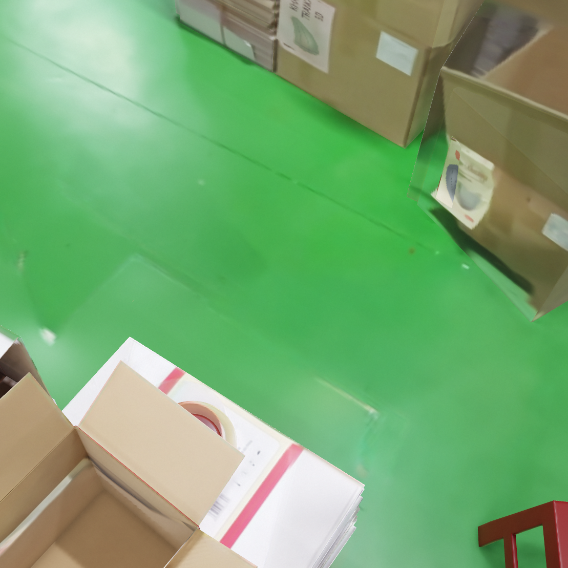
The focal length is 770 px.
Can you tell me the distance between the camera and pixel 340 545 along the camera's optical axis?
3.429ft

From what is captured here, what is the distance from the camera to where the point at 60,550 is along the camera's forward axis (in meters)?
0.919

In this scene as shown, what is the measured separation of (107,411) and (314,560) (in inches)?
13.03

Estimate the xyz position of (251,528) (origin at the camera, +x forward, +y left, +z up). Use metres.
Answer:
(0.946, 0.041, -0.304)

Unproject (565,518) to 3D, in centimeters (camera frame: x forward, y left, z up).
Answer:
(124.0, -45.7, -38.1)

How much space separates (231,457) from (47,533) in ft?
0.964

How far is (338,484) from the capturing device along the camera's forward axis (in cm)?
98.3

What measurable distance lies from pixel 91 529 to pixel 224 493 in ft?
0.550

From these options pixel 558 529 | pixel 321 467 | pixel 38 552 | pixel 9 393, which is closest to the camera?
pixel 9 393

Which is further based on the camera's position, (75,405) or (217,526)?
(75,405)

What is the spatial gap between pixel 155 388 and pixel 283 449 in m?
0.283

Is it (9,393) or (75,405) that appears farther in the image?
(75,405)

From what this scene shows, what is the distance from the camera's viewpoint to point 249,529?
945mm

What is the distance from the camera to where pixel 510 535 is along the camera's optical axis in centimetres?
138.1

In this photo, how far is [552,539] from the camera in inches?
48.55

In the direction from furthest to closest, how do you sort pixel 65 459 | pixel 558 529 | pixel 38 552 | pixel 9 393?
pixel 558 529 > pixel 38 552 > pixel 65 459 > pixel 9 393

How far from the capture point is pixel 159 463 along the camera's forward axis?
2.516 ft

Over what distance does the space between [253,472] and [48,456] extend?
0.968 ft

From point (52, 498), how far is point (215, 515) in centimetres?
20.8

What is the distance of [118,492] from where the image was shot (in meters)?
0.916

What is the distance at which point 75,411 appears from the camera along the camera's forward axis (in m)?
1.020

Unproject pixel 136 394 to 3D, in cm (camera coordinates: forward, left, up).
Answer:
(78.5, 15.1, -11.4)
